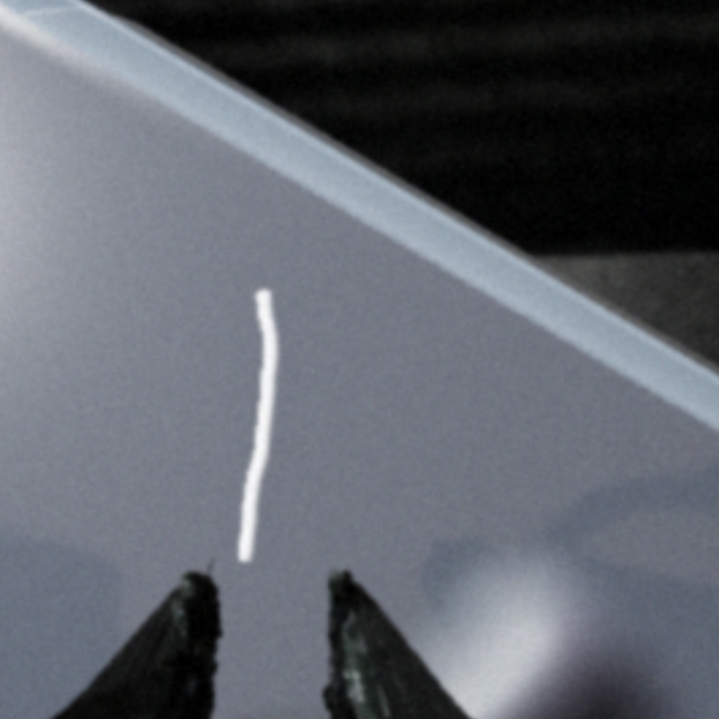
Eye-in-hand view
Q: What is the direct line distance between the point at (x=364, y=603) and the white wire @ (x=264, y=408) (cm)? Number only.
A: 5.3
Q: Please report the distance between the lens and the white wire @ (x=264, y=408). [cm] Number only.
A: 12.8
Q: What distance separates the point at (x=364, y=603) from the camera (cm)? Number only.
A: 8.4
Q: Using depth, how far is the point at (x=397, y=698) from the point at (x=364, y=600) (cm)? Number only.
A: 2.3
